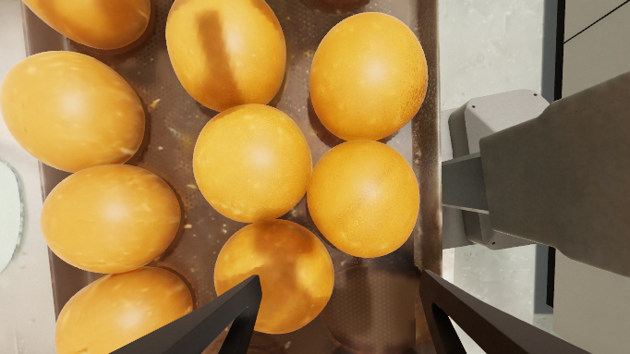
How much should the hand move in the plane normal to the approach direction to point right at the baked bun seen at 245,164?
Left by 6.8cm and up by 4.5cm
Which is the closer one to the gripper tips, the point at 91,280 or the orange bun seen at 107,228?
The orange bun seen at 107,228
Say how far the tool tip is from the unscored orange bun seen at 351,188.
6.7cm
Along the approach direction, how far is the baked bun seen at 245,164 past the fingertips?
6.6cm
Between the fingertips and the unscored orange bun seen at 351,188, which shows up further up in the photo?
The unscored orange bun seen at 351,188
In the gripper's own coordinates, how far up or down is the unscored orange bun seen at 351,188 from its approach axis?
Up by 3.0cm
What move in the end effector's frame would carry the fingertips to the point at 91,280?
Left by 26.9cm, down by 9.0cm and forward by 9.2cm
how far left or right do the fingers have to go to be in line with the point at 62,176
Left by 28.2cm
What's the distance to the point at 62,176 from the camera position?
21.9cm
